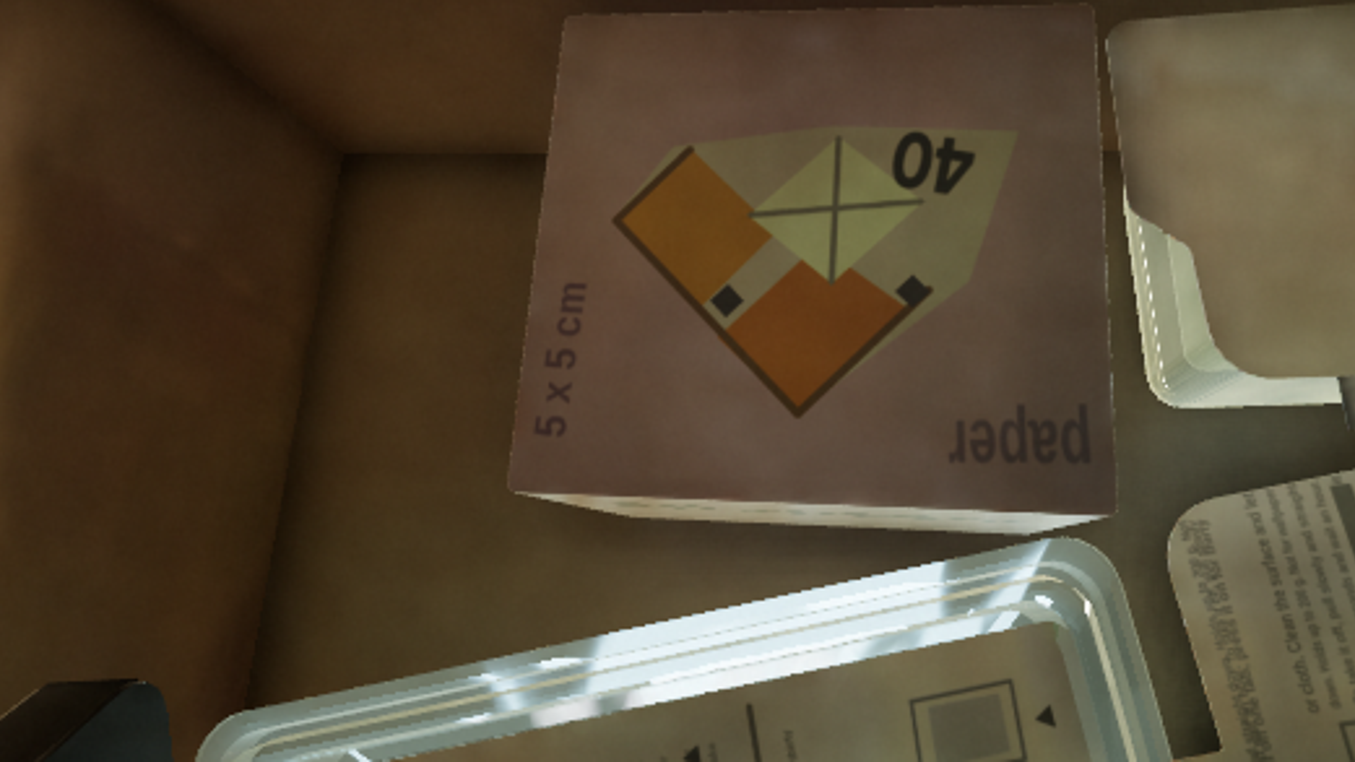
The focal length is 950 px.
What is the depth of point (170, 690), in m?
0.133
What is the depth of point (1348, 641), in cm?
11.4
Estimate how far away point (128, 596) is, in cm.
12.6
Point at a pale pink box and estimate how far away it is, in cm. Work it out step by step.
Location: (690, 253)
Opposite edges: (533, 269), (1107, 269)
Size in the image = 1107 - 533 = 574 px
Actual size ~ 6.1 cm
Depth = focal length * actual size / size in the image = 950 * 6.1 / 574 = 10.1 cm
